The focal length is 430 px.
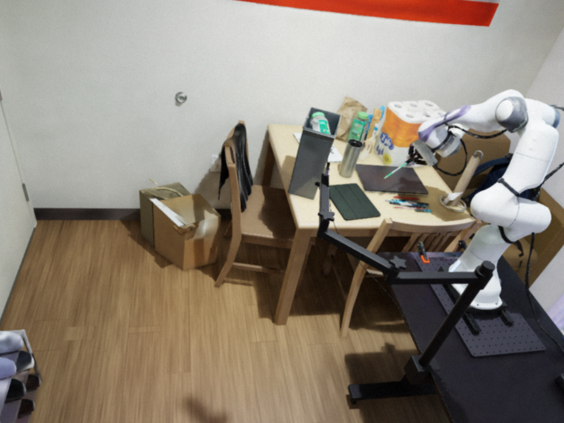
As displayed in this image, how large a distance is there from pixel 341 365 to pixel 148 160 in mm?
1589

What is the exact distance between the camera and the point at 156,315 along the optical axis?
227.4cm

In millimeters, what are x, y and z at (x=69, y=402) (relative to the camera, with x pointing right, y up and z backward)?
(-929, -834, -1866)

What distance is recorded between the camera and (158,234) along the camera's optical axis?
2.508m

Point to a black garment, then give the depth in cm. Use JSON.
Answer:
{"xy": [240, 153], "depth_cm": 222.7}

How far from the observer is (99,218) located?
8.976 ft

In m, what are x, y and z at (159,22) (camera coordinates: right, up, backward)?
(-0.593, 0.915, -2.050)

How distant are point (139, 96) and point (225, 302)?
122.4 centimetres

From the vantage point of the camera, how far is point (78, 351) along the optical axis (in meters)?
2.049

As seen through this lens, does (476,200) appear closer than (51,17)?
Yes

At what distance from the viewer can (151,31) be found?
6.787 feet

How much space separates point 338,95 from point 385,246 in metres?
0.910

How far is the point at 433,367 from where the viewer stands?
1407mm

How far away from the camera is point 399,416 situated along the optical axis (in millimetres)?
2069

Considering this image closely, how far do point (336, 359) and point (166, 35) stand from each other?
1.858 m

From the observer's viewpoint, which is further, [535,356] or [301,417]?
[301,417]

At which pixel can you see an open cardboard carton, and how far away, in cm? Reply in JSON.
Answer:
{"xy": [194, 238], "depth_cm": 240.1}

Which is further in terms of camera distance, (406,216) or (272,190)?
(272,190)

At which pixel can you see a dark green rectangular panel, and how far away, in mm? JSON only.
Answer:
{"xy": [342, 197], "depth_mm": 2056}

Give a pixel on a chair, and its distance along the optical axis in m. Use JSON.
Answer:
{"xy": [256, 222], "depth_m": 2.290}

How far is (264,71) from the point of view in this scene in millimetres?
2311
